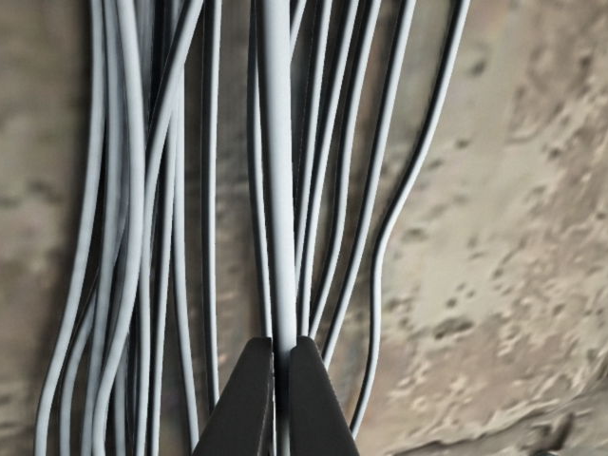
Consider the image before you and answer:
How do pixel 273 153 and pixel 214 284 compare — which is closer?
pixel 273 153

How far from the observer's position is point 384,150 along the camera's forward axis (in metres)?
0.200

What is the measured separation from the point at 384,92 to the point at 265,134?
0.373ft

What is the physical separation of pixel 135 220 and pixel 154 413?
0.075m

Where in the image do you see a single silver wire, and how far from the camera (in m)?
(266, 44), 0.074 m

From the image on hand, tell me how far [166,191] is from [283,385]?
0.072 metres

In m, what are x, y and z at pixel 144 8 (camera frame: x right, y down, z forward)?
(-0.031, -0.043, 0.147)

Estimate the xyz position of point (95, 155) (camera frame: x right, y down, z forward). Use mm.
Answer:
(-44, -15, 160)

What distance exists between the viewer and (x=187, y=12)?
141 millimetres

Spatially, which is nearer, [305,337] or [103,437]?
[305,337]

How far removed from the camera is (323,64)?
175mm

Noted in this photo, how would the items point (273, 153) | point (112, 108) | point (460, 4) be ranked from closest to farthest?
point (273, 153) < point (112, 108) < point (460, 4)

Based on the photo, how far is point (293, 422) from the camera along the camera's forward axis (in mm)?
88

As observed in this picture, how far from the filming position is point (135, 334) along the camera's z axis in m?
0.196

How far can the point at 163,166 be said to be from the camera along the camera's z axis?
165 mm

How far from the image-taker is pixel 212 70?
0.529 feet

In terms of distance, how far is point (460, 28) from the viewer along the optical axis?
0.189m
